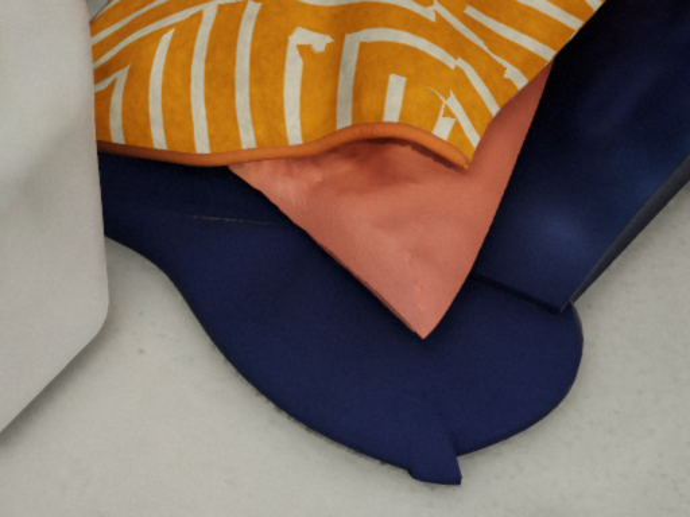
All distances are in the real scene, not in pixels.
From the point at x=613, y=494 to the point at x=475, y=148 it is 142 millimetres.
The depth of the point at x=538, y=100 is 681 millimetres.
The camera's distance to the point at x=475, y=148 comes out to 628 millimetres.
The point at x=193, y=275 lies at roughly 644 millimetres from the camera.
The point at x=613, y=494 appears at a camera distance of 604 millimetres.
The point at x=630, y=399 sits 636 millimetres from the camera.
